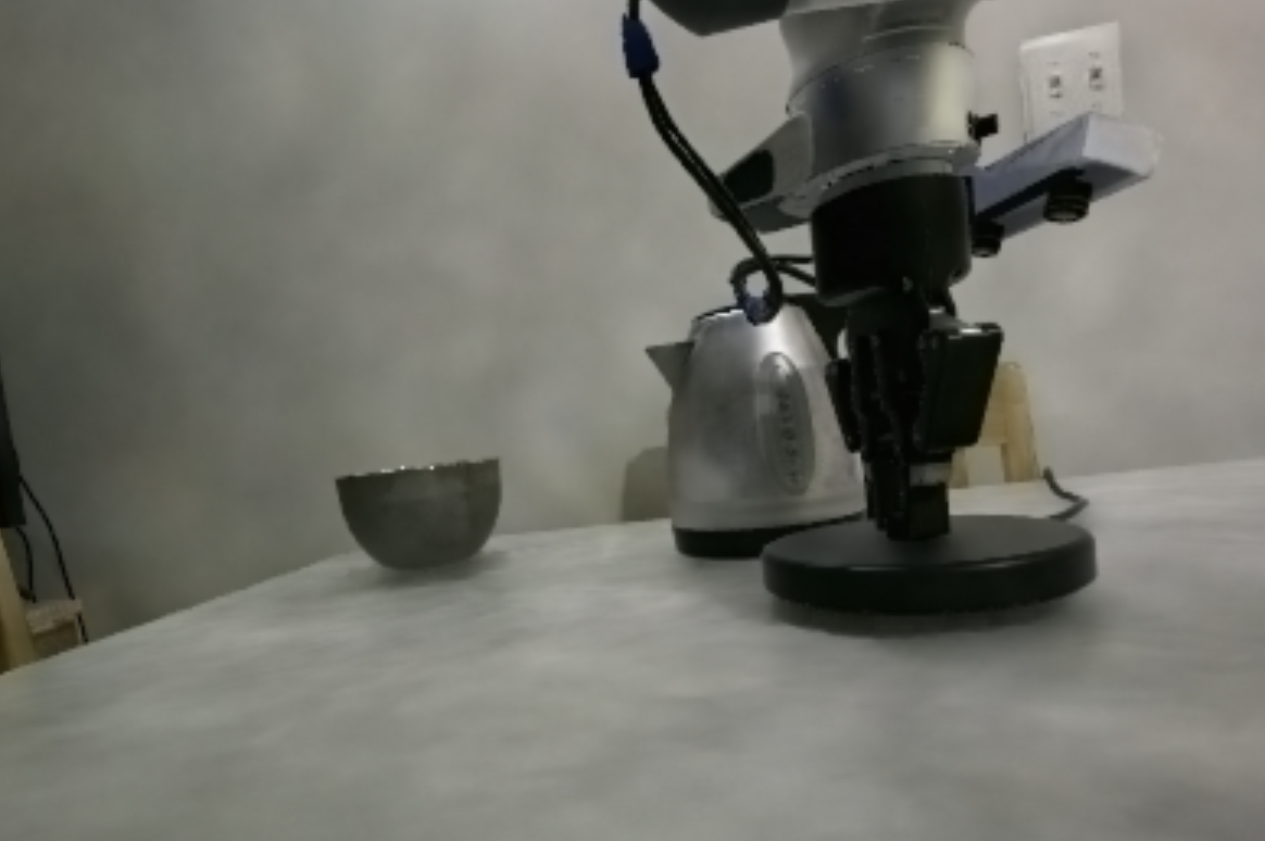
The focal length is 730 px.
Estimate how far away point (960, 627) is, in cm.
32.8
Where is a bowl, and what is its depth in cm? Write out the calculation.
Position in the image: (441, 519)
Opposite edges: (349, 527), (498, 508)
Apparent span = √((498 - 349)² + (527 - 508)²) = 150 px
Physical span ≈ 13.8 cm
Depth = focal length × physical span / apparent span = 730 × 13.8 / 150 = 67.2 cm
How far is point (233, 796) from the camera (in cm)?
24.4
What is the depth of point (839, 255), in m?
0.36
